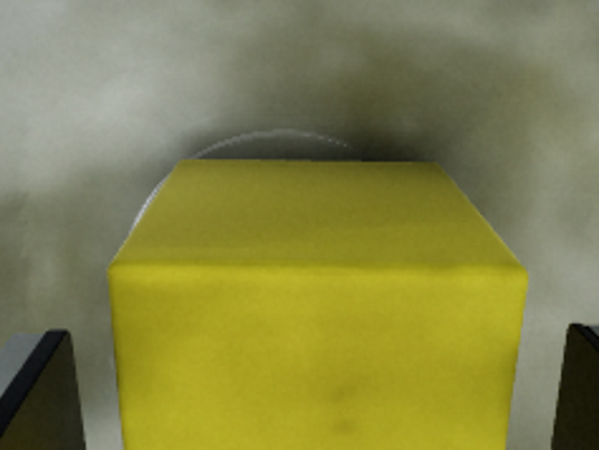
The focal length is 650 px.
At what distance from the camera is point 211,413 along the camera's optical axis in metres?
0.08

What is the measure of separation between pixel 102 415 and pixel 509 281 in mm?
91

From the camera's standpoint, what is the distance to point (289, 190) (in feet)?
0.34

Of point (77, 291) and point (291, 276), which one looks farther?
point (77, 291)

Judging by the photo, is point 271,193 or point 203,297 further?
point 271,193

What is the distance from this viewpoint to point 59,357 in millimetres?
78

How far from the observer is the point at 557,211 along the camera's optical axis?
0.370 ft

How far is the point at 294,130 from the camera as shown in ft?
0.40

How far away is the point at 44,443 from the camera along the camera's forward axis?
0.07m

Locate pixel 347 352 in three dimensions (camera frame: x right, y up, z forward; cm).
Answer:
(0.6, -1.5, 7.9)

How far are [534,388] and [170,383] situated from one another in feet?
0.25

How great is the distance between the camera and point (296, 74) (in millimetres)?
113

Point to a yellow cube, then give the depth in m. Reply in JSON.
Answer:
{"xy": [307, 372], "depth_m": 0.079}

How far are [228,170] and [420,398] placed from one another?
2.05 inches

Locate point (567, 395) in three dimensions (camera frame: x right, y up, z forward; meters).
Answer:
(0.035, -0.022, 0.088)

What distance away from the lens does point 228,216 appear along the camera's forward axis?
0.296ft

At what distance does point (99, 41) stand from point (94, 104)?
0.01 metres
